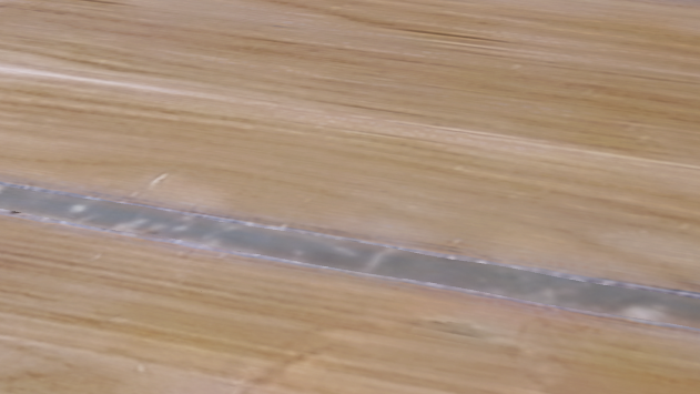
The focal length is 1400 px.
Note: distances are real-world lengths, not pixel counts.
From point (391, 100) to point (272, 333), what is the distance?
0.167 meters

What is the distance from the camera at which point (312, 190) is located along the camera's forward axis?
52.7cm

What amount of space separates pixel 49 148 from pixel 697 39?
29.1cm

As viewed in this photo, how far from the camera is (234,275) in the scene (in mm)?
480

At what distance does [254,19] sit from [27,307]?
0.789 ft

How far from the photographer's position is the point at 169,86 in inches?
23.94

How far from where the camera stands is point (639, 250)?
19.04 inches

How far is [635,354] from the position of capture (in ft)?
1.423

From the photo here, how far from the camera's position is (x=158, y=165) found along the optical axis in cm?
54.8

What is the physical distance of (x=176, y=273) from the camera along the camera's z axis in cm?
48.3

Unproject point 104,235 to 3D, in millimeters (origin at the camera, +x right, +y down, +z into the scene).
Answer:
(-88, 14, 505)

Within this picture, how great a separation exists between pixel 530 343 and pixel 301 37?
25.2 cm

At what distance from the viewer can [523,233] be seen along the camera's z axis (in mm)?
496

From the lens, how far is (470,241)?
19.39 inches

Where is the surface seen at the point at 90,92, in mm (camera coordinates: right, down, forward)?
(-112, -45, 605)

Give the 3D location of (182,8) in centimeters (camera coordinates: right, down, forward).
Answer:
(-8.2, -9.2, 68.2)
